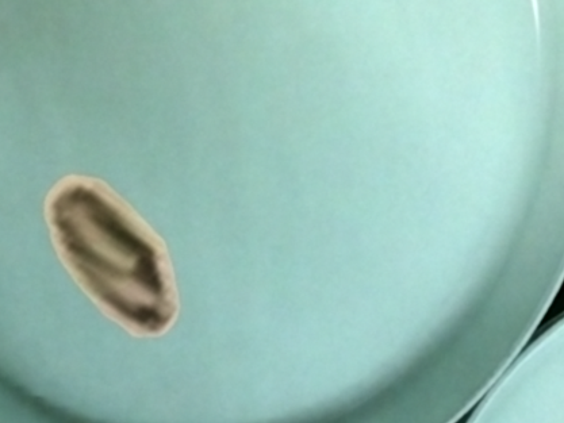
Depth to pixel [56, 88], please.
A) 17.2 inches B) 8.9 inches

B

How far from the camera would you say pixel [315, 266] is?
A) 45.8 inches B) 28.1 inches C) 17.3 inches D) 10.6 inches

D

what is distance of pixel [280, 19] to the camera
A) 2.3 inches B) 1.1 inches C) 9.8 inches D) 4.7 inches

C

please estimate depth for pixel [207, 243]
A) 4.7 inches B) 9.9 inches

B

Please estimate how far pixel [207, 243] lies from pixel [315, 266].
A) 1.3 inches B) 0.6 inches C) 2.4 inches D) 0.3 inches

A

Estimate depth: pixel [199, 293].
A) 2.4 inches B) 4.9 inches C) 10.0 inches

C

depth of pixel [164, 373]
A) 16.1 inches B) 10.0 inches

B

Compute the norm of the vector from pixel [254, 368] to pixel [280, 19].
A) 6.2 inches B) 3.4 inches

B

